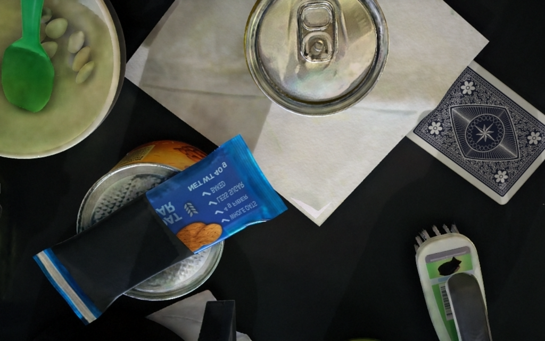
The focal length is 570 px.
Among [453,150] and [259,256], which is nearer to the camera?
[453,150]

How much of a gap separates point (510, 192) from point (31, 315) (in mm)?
349

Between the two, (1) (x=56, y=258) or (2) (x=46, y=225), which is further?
(2) (x=46, y=225)

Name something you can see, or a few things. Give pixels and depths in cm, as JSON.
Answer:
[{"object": "green spoon", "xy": [23, 72], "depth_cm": 33.8}, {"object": "brush", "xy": [448, 294], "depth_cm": 34.1}, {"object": "seed", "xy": [59, 23], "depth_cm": 34.5}]

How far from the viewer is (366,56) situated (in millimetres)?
219

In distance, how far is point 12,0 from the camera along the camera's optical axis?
0.34 metres

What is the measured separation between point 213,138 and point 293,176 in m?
0.06

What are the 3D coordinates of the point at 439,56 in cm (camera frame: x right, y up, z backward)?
(10.4, 7.1, -35.3)

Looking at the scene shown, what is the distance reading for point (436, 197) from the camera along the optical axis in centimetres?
38.7

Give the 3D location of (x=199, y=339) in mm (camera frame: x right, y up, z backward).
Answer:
(-17, -38, -130)

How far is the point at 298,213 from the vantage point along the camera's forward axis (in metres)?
0.39

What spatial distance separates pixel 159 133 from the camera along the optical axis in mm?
376

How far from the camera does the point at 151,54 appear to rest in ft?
1.17

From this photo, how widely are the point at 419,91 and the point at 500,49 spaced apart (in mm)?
60

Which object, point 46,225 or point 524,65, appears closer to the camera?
point 524,65

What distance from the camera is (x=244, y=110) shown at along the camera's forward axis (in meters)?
0.36

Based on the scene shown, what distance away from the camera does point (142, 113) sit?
37.2cm

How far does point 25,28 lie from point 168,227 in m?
0.13
